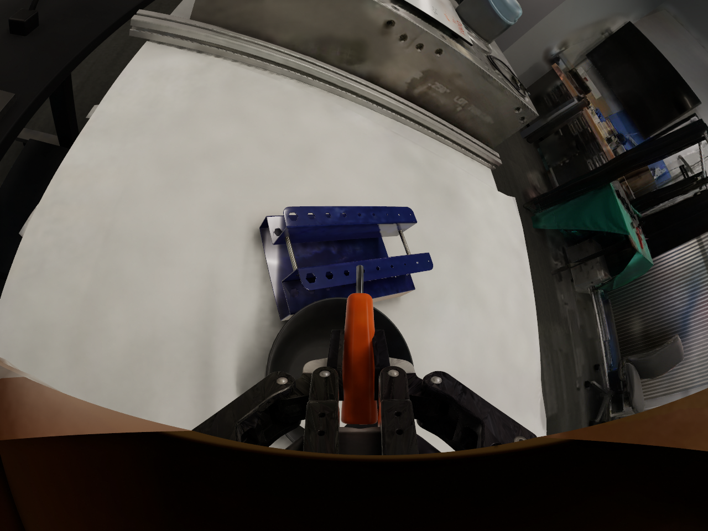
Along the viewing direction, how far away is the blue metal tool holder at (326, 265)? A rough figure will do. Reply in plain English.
Looks like 0.34 m.
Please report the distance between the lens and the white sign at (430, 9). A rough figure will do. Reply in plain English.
0.51 m from the camera.
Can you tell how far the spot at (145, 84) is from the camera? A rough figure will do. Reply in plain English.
0.38 m from the camera.
